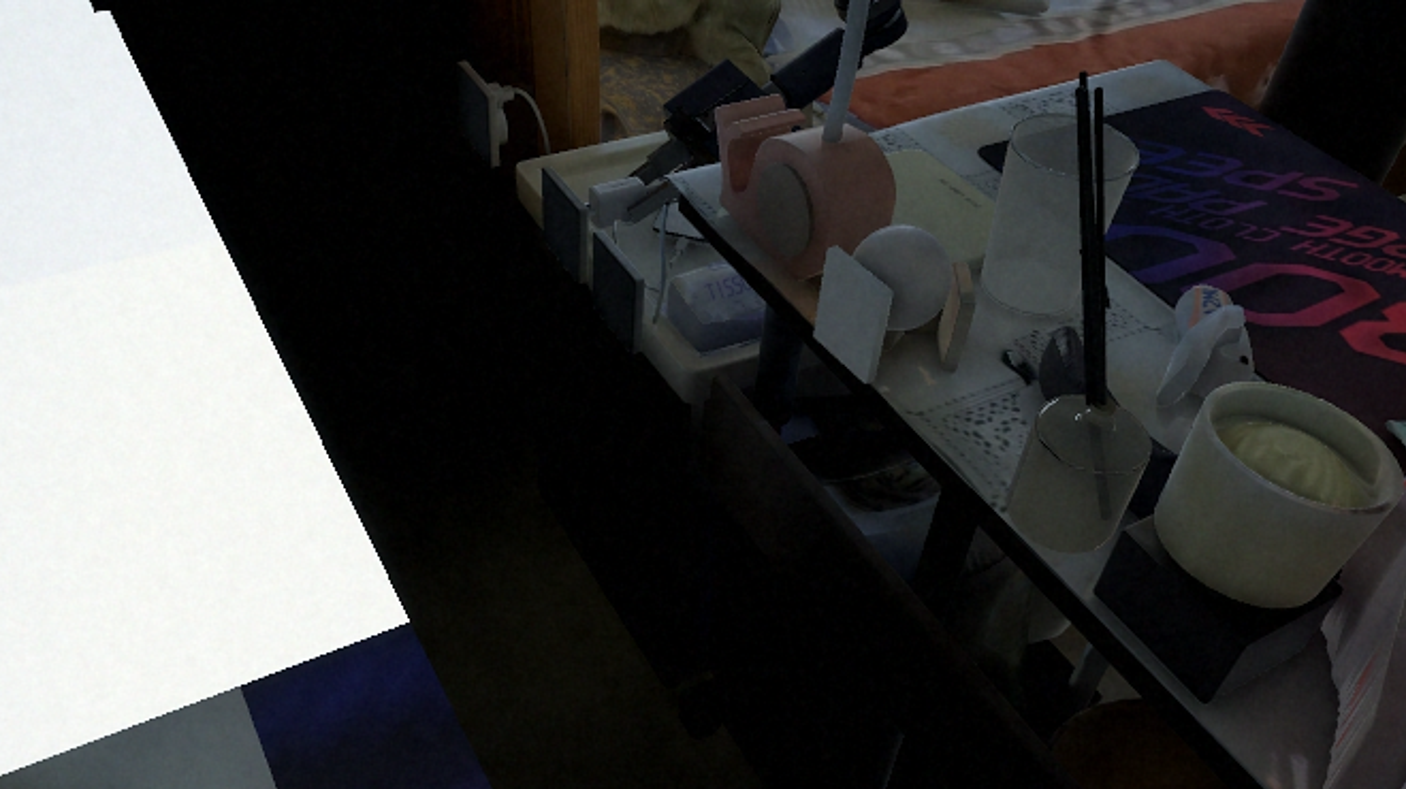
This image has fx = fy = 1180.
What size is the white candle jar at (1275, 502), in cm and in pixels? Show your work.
True span: about 11.1 cm
Edge pixels: (1229, 596), (1326, 401)
Span in the image = sqrt((1326 - 1229)^2 + (596 - 401)^2) = 218 px
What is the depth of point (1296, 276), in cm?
89.4
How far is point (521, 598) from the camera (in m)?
1.55
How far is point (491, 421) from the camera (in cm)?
178.7
